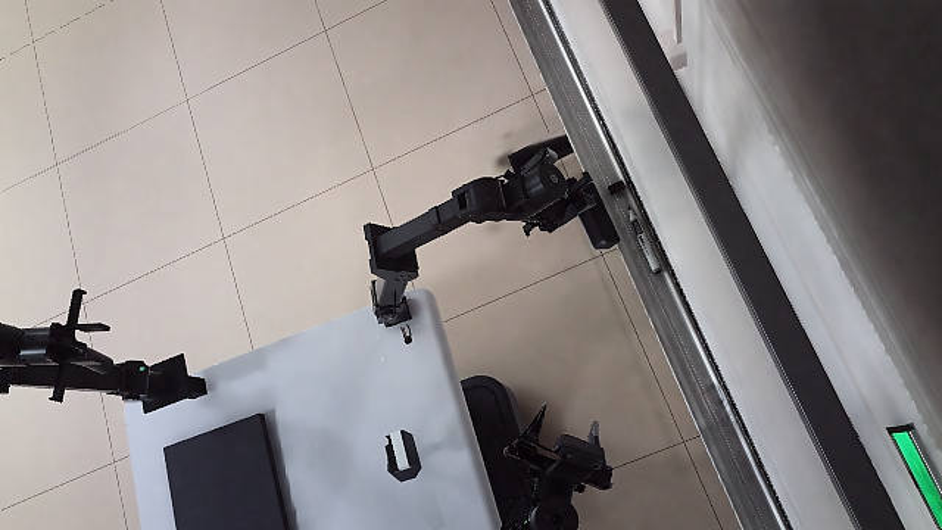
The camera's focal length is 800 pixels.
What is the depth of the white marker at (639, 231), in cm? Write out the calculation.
Real size ≈ 13.7 cm
Endpoints: (628, 207), (658, 273)
Size in pixels = √((658 − 628)² + (273 − 207)²) = 72 px
Depth = focal length × real size / size in pixels = 800 × 13.7 / 72 = 152.2 cm
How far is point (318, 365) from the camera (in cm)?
181.4
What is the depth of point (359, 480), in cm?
171.7
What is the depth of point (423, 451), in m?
1.701
